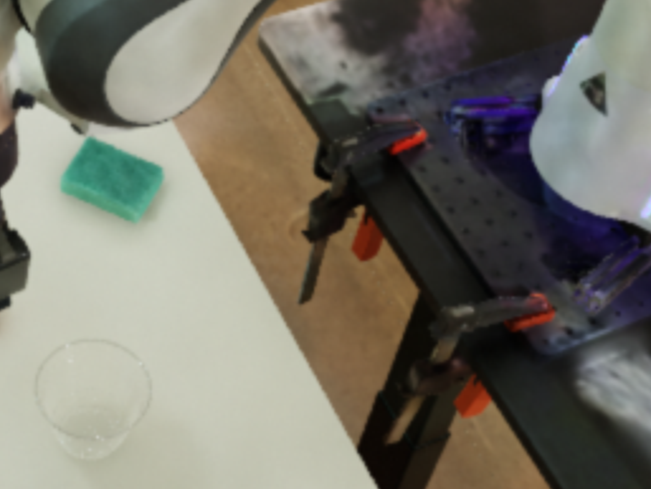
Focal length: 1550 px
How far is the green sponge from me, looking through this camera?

1.45 meters

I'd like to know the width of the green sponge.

0.08 meters

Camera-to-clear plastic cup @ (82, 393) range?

1.32 meters

